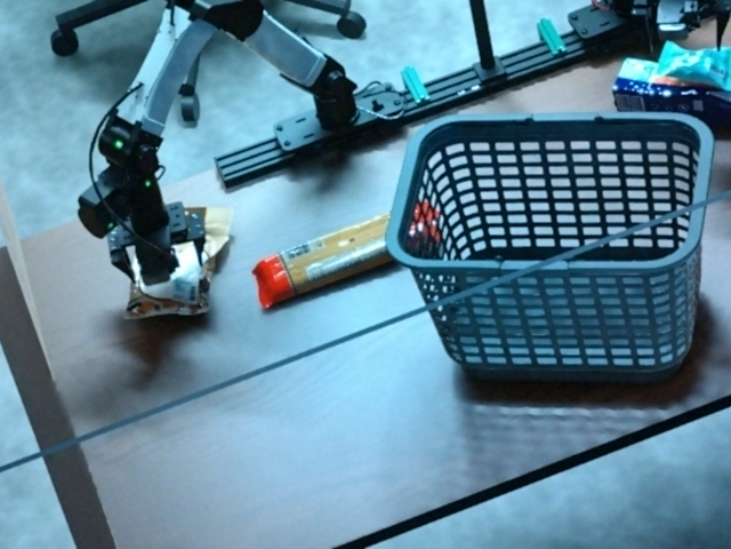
Prompt: Tell me the distance between the camera and the surface at (619,209). Use feet.
Response: Roughly 14.9 ft

Prompt: Any idea how far the dark grey plastic basket at pixel (632,124) is from the small teal packet at pixel (689,63)? Use feet.
Response: Roughly 1.2 ft

Prompt: depth of the dark grey plastic basket at pixel (632,124)
Use feet.
Response: Roughly 14.5 ft

Prompt: Between the surface at (62,31) and the small teal packet at pixel (689,63), which is further from where the shot was taken?
Response: The surface at (62,31)

Prompt: What distance is the surface at (484,512) from the camera at? Use feet.
Response: Roughly 17.4 ft

